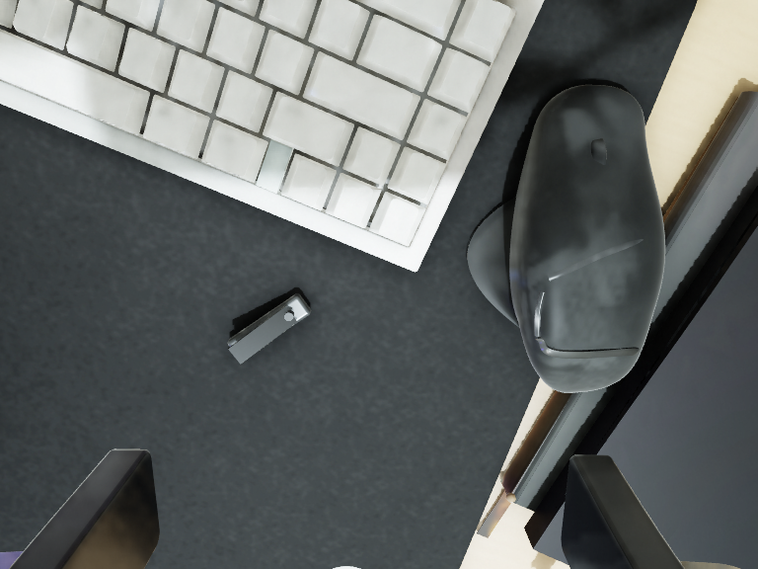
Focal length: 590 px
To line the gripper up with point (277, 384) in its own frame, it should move 44 millimetres left and 46 millimetres down.
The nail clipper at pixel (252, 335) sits 143 millimetres from the gripper's fingertips.
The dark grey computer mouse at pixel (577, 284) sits 130 millimetres from the gripper's fingertips.
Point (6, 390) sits 228 millimetres from the gripper's fingertips.
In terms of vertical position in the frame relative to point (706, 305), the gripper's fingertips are further down.
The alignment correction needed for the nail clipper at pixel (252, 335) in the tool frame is 52 millimetres left and 16 millimetres down.
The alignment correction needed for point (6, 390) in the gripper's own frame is 172 millimetres left and 47 millimetres down.
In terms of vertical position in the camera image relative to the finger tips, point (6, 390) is further up.
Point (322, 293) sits 148 millimetres from the gripper's fingertips.
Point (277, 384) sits 160 millimetres from the gripper's fingertips.
